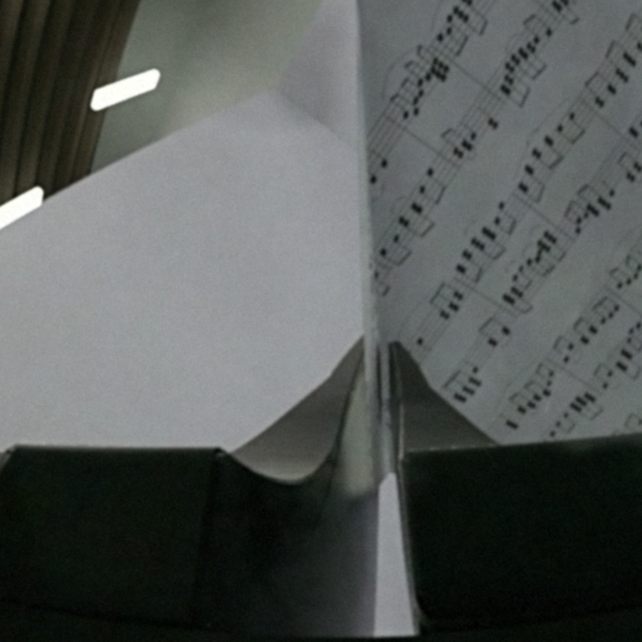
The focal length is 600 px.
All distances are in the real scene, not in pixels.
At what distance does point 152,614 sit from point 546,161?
15.3cm

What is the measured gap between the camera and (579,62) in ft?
0.461

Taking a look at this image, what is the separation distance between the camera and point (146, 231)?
558mm

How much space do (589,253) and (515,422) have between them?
0.198ft

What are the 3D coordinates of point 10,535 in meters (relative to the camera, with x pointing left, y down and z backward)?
(0.022, 0.015, -0.036)

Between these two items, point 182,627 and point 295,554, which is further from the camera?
point 295,554

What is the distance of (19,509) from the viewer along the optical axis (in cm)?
3.7

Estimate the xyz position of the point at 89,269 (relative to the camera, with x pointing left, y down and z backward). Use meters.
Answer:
(0.205, -0.042, -0.503)

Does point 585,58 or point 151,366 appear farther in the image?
point 151,366

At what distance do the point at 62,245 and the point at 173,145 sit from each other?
0.208m

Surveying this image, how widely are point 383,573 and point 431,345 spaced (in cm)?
34.0

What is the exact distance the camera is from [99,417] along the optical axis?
428 mm

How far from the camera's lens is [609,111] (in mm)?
146

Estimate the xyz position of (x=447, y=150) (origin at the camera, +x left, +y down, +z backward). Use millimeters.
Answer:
(-32, -44, -147)

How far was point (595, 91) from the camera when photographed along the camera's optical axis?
0.472ft

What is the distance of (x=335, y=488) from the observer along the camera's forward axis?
0.078 metres

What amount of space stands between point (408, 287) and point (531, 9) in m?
0.082

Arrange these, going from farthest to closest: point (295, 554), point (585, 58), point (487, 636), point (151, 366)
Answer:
point (151, 366)
point (585, 58)
point (295, 554)
point (487, 636)

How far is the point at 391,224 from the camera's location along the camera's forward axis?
153 mm

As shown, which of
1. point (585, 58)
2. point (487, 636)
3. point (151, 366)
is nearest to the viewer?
point (487, 636)

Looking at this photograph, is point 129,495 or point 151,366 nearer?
point 129,495

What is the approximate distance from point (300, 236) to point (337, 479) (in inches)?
23.04

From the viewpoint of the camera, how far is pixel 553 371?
179 millimetres
